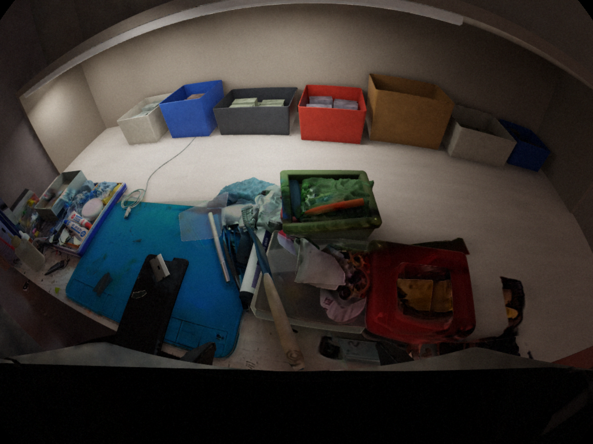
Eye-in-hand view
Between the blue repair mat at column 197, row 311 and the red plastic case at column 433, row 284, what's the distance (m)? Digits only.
0.248
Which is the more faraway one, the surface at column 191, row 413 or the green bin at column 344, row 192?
green bin at column 344, row 192
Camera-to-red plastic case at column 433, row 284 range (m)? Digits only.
0.207
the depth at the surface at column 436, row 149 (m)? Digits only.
0.440
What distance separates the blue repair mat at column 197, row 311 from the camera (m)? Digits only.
0.247
